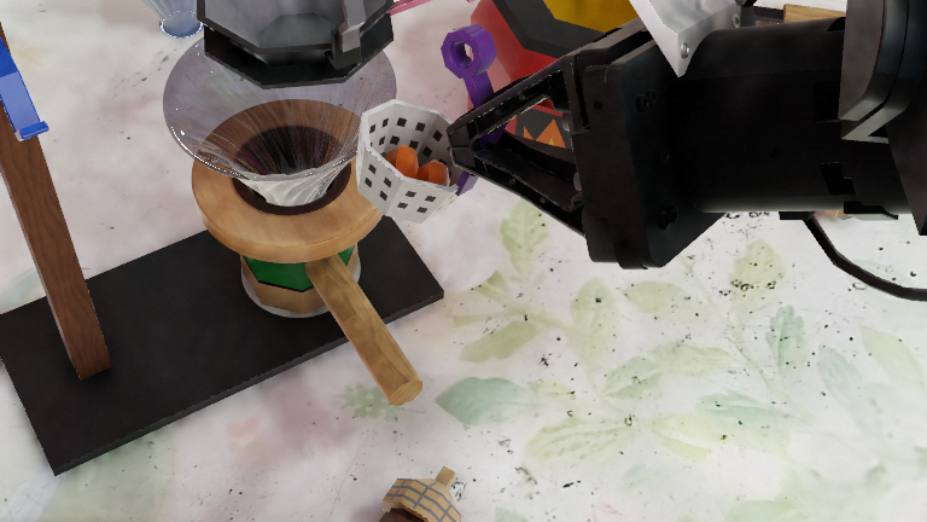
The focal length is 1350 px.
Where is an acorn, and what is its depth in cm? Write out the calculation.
Pixel: (426, 499)
Endpoints: (387, 494), (452, 494)
Size in pixels = 452 - 387 = 65 px
True size ~ 3.1 cm
Distance from the camera = focal length * true size / size in pixels = 1350 * 3.1 / 65 = 64.4 cm
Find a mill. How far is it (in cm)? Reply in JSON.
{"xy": [348, 296], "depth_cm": 68.2}
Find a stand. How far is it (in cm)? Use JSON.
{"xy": [216, 346], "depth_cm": 72.0}
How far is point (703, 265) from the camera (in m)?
0.771
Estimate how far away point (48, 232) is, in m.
0.616
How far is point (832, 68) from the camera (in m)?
0.393
